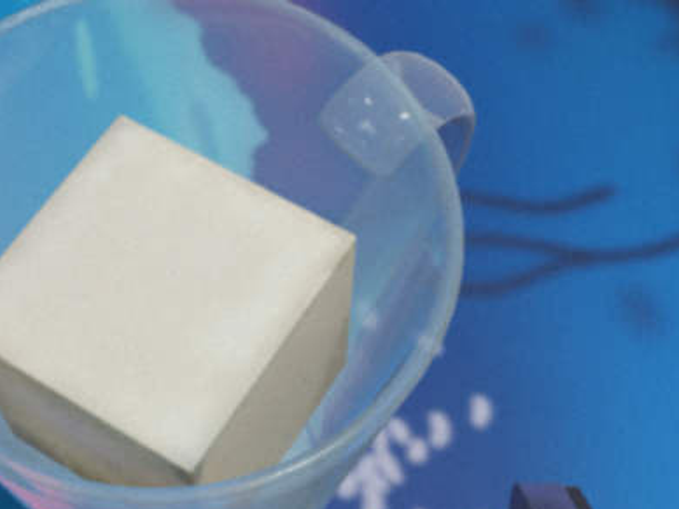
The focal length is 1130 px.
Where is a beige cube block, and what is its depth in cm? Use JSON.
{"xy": [151, 237], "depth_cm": 19.3}
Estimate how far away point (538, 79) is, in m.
0.340
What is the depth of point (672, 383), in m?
0.302
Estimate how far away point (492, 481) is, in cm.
28.9
